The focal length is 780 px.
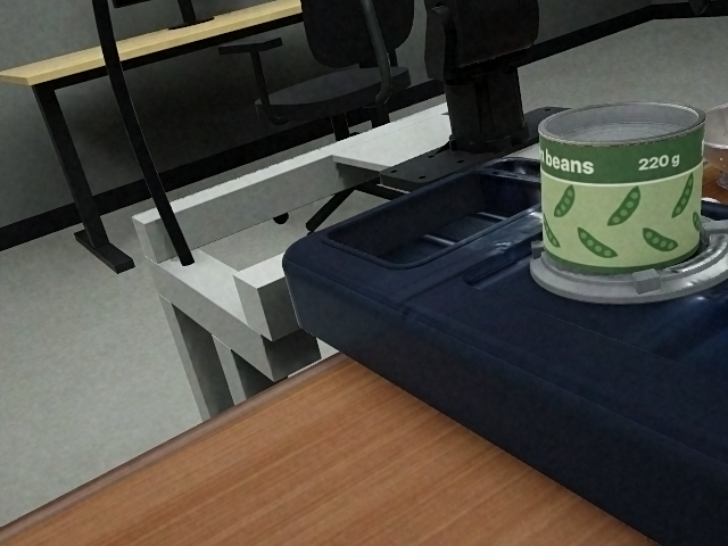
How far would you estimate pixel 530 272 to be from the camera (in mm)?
343

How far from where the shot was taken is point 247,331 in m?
0.554

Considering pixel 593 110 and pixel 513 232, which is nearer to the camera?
pixel 593 110

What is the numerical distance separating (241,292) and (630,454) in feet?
1.111

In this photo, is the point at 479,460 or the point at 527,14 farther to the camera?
the point at 527,14

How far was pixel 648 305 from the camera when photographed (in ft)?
0.976

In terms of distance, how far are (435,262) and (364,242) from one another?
95mm

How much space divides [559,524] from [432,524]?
4.3cm

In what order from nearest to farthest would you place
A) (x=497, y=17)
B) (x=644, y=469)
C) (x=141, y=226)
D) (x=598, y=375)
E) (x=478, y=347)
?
(x=644, y=469)
(x=598, y=375)
(x=478, y=347)
(x=497, y=17)
(x=141, y=226)

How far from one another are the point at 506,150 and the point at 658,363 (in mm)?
414

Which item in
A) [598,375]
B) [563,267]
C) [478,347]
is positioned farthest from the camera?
[563,267]

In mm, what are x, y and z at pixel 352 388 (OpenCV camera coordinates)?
(-6, 54, 368)

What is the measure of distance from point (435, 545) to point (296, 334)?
0.296m

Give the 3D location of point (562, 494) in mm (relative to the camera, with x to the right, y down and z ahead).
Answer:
(70, 78, 273)

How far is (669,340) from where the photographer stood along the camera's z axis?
0.893 feet

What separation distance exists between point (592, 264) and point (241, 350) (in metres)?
0.337

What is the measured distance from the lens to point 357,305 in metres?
0.361

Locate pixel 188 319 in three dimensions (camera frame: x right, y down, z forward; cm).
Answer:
(-16.7, 4.4, 73.8)

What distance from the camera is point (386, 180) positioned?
0.653 meters

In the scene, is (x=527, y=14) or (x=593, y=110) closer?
(x=593, y=110)

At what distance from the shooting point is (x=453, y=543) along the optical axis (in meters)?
0.263

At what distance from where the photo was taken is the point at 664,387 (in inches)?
9.51

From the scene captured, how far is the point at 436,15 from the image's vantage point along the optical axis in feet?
1.972
